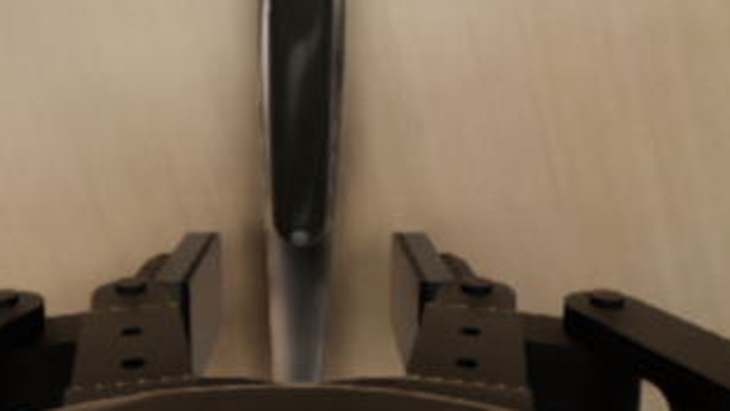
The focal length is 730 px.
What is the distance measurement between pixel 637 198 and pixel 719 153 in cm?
2.3

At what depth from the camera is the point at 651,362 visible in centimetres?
9.8

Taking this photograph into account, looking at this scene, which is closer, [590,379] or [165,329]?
[165,329]

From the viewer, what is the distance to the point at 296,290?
7.05 inches

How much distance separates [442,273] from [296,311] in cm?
6.0

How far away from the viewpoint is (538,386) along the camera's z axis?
113mm

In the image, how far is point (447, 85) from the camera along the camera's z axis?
181 millimetres

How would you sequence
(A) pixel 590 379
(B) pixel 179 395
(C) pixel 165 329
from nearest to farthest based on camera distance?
1. (B) pixel 179 395
2. (C) pixel 165 329
3. (A) pixel 590 379

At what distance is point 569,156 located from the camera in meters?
0.186

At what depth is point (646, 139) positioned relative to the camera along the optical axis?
7.35 inches

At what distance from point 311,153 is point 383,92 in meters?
0.028

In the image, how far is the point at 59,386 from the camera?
0.108 metres

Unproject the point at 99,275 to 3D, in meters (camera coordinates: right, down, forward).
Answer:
(-0.068, 0.018, 0.185)

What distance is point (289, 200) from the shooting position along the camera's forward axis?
16.8 centimetres

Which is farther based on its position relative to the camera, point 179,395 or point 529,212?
point 529,212

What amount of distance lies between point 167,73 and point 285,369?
0.256 feet

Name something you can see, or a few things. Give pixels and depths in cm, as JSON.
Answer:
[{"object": "silver ladle", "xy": [299, 106], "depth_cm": 16.2}]

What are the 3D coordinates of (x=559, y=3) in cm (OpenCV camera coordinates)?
(4.7, -4.9, 17.8)
